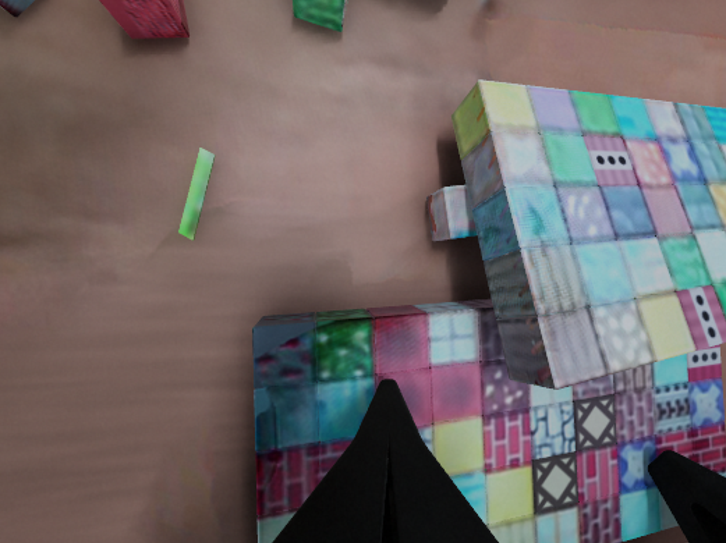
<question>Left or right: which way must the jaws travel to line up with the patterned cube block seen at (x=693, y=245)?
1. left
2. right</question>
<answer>2. right</answer>
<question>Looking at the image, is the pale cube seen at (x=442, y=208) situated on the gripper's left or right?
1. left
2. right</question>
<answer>2. right</answer>
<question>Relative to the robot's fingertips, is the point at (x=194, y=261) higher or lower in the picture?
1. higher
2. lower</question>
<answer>1. higher</answer>
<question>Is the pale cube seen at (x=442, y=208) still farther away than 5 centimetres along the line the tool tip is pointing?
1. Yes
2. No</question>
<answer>2. No</answer>
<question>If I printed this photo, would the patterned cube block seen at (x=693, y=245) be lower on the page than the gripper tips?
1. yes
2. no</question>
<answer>2. no</answer>
